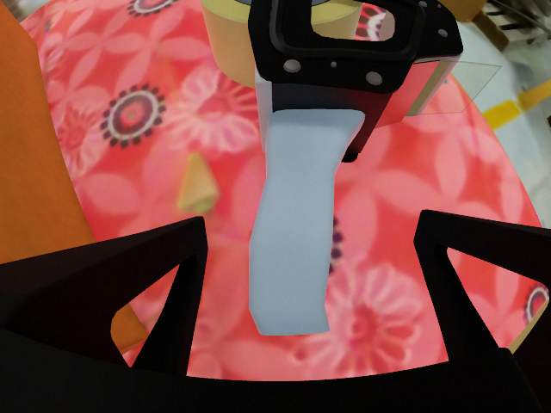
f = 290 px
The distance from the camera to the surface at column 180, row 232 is 7.2 cm.
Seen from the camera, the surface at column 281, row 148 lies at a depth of 12.6 cm.
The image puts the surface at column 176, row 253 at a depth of 6.9 cm.
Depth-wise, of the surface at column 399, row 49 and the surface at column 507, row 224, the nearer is the surface at column 507, row 224.
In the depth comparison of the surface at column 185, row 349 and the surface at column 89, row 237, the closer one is the surface at column 185, row 349.
